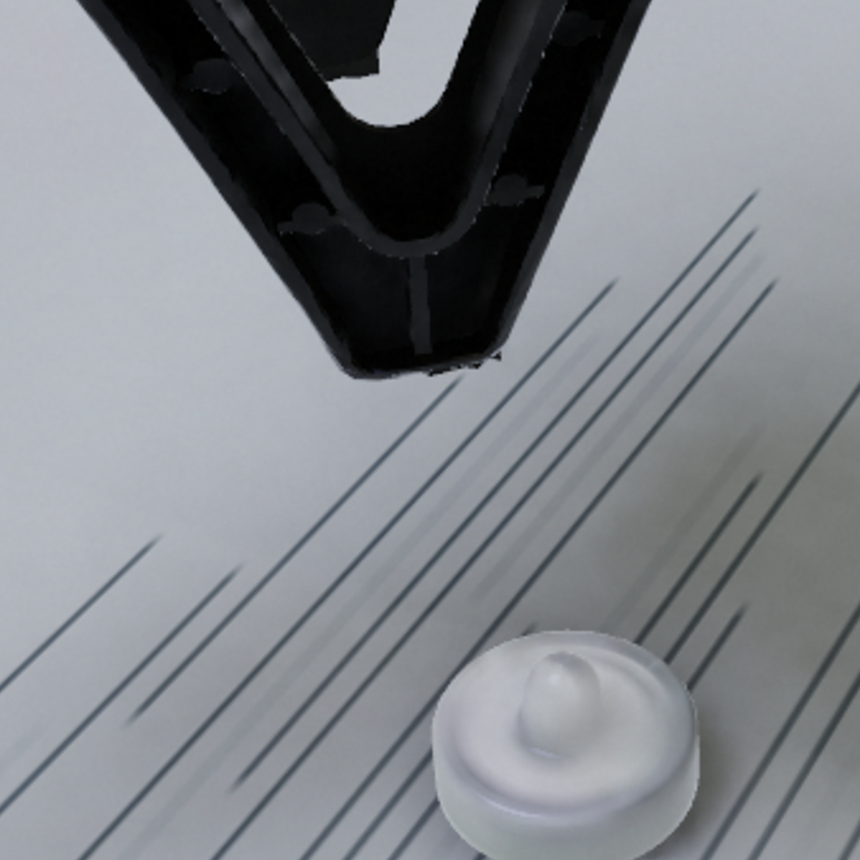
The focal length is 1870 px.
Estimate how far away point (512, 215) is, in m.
0.147
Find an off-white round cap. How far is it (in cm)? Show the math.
Position in the image: (550, 769)
Edges: (433, 753), (699, 753)
Apparent size = 699 - 433 = 266 px
Real size ≈ 2.9 cm
Distance = focal length × real size / apparent size = 1870 × 2.9 / 266 = 20.4 cm
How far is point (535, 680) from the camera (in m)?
0.201
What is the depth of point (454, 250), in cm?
14.8
